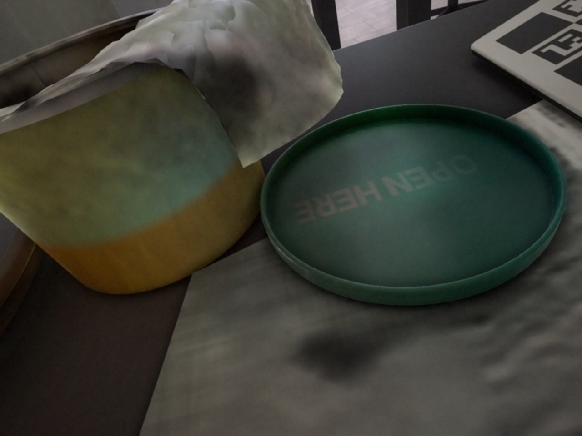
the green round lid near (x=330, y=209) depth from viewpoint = 10.7cm
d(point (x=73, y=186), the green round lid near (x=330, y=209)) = 7.0cm
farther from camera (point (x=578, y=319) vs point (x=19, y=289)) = Point (x=19, y=289)
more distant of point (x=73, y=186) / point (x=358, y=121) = Point (x=358, y=121)
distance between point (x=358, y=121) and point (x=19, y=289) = 13.5cm
